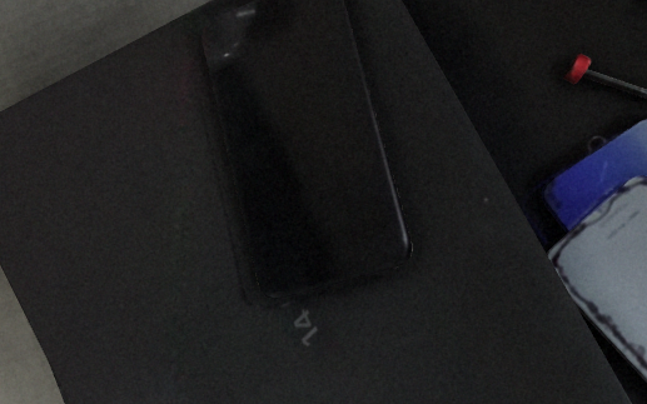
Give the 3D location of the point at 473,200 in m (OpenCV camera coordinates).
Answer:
(0.073, -0.001, 0.330)

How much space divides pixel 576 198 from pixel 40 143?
28.5cm

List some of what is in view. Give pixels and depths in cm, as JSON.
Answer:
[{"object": "red-capped rod", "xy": [578, 66], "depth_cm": 37.0}, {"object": "black phone", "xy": [290, 176], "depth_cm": 32.8}]

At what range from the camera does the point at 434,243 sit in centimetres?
32.8

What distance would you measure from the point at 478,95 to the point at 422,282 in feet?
0.406

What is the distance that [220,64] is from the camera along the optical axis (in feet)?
1.114

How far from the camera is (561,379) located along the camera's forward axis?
0.315 m

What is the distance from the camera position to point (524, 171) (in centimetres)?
37.9

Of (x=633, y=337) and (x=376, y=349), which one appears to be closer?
(x=376, y=349)

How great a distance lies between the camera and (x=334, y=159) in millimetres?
328

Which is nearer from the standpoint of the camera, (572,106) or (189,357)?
(189,357)

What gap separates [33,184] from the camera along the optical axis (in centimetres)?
34.6

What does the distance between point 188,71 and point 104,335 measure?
0.142 m

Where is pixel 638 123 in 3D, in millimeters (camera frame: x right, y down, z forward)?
(168, -42, 366)

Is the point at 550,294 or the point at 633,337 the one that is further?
the point at 633,337

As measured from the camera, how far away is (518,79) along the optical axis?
0.388m

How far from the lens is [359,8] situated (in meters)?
0.349

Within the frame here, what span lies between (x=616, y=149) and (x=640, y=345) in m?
0.102
